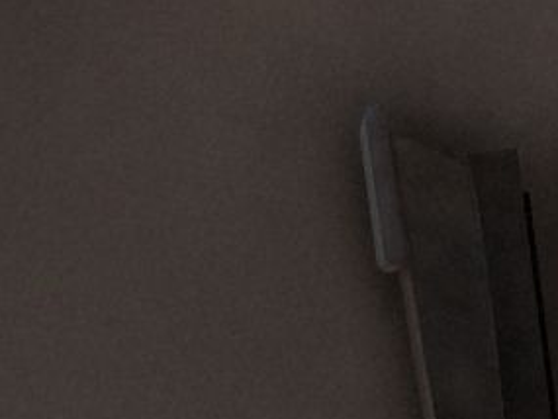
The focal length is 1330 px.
How far back from the lens is point 480,163? (Unit: metres) Number only.
Answer:
0.185
What's the distance to point 394,149 from the camera position? (Unit: metres) Number only.
Answer:
0.183
what is distance of point 478,192 to the camera
(Unit: metres) Number only.
Answer:
0.184
Camera-to-point 457,316 range? (Unit: metres) Number only.
Answer:
0.180
